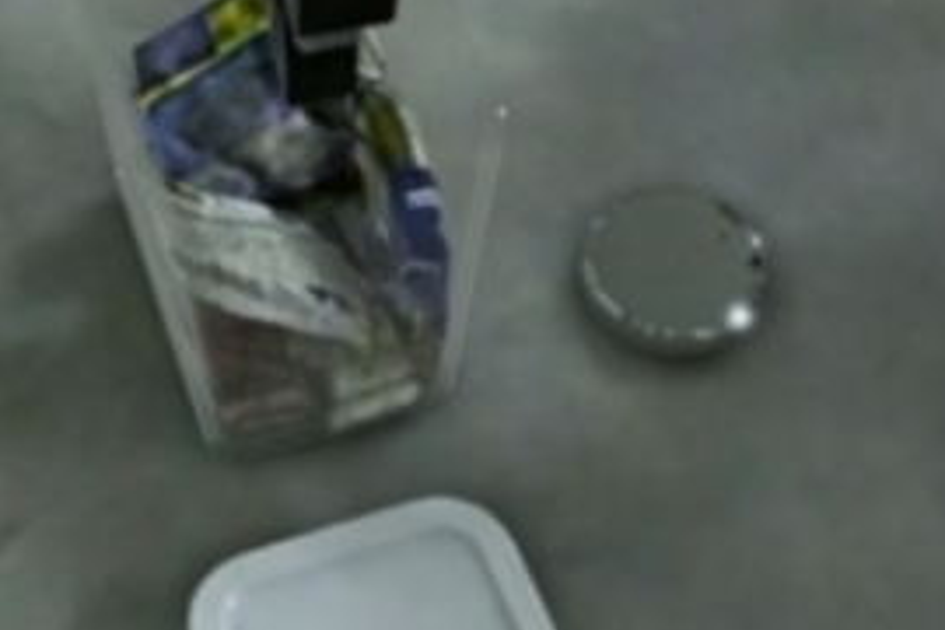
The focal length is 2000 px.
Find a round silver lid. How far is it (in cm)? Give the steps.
Location: (694, 250)
Edge pixels: (581, 271), (765, 271)
Span in the image = 765 - 581 = 184 px
Real span ≈ 6.4 cm
Distance from the camera = focal length × real span / span in the image = 2000 × 6.4 / 184 = 69.6 cm
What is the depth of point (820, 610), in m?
0.642
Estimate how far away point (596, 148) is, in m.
0.748
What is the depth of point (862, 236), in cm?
72.5
